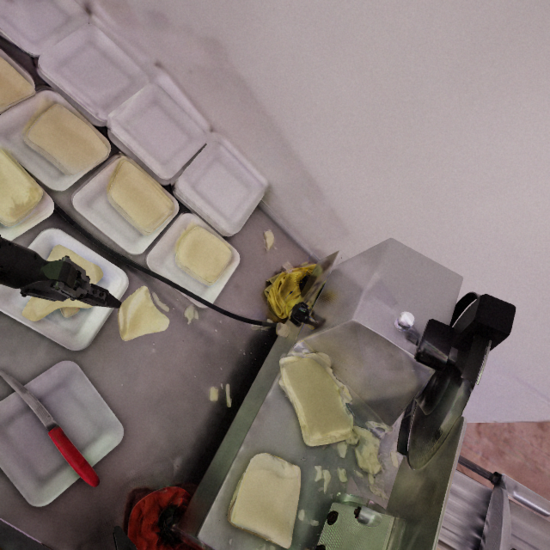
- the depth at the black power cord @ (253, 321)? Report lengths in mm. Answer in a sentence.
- From where the picture was taken, the black power cord @ (253, 321) is about 790 millimetres away.
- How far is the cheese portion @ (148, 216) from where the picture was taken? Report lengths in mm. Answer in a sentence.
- The cheese portion @ (148, 216) appears at a camera distance of 790 millimetres.
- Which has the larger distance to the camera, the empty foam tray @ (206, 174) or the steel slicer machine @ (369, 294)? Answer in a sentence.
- In this photo, of the empty foam tray @ (206, 174) and the steel slicer machine @ (369, 294), the more distant one is the empty foam tray.
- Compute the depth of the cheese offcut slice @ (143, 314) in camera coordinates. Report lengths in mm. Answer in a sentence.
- The estimated depth of the cheese offcut slice @ (143, 314) from the camera is 636 millimetres.
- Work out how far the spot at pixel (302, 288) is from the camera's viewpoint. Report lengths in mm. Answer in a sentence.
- Along the camera's viewing axis, the spot at pixel (302, 288) is 932 millimetres out.
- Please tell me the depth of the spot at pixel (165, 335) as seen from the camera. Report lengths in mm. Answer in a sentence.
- From the viewpoint of this photo, the spot at pixel (165, 335) is 774 millimetres away.
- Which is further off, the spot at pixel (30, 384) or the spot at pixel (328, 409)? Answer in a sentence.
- Seen from the camera, of the spot at pixel (30, 384) and the spot at pixel (328, 409) the further one is the spot at pixel (328, 409).
